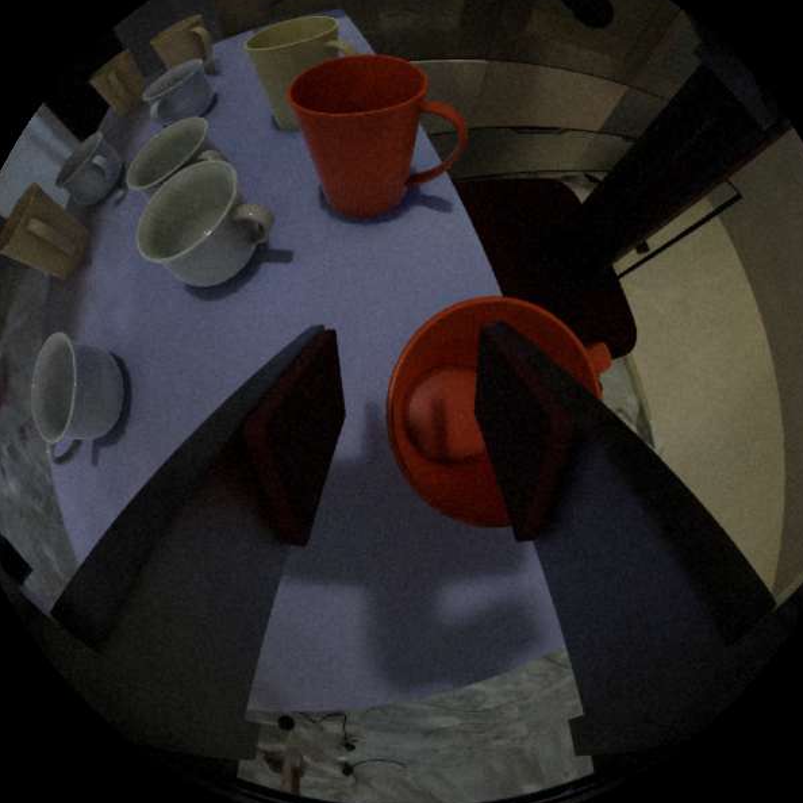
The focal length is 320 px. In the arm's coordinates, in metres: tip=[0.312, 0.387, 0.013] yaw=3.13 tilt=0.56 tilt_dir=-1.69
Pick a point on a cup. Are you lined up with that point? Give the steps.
Cup: pixel (191, 215)
Spot straight below the gripper: (400, 392)
Offset right in the picture ~ -0.168 m
Offset up in the picture ~ 0.146 m
Picture right, in the arm's axes = (cos(yaw), sin(yaw)) = (cos(3.13), sin(3.13)) = (-1.000, 0.012)
Picture up, in the arm's axes = (-sin(yaw), cos(yaw)) = (-0.012, -1.000)
Move = offset right * picture right + offset up * picture up = -0.168 * (-1.000, 0.012) + 0.146 * (-0.012, -1.000) = (0.166, -0.148) m
Target = tip + move = (0.312, 0.387) + (0.166, -0.148) = (0.478, 0.239) m
Distance to move = sqrt(0.166**2 + (-0.148)**2) = 0.222 m
Lined up (within 0.02 m)? 0.222 >= 0.02, so no
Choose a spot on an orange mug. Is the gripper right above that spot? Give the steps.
Orange mug: pixel (334, 102)
Spot straight below the gripper: (400, 392)
Offset right in the picture ~ -0.045 m
Offset up in the picture ~ 0.204 m
Picture right, in the arm's axes = (cos(yaw), sin(yaw)) = (cos(3.13), sin(3.13)) = (-1.000, 0.012)
Picture up, in the arm's axes = (-sin(yaw), cos(yaw)) = (-0.012, -1.000)
Move = offset right * picture right + offset up * picture up = -0.045 * (-1.000, 0.012) + 0.204 * (-0.012, -1.000) = (0.043, -0.205) m
Target = tip + move = (0.312, 0.387) + (0.043, -0.205) = (0.355, 0.182) m
Distance to move = sqrt(0.043**2 + (-0.205)**2) = 0.209 m
Lined up (within 0.02 m)? 0.209 >= 0.02, so no
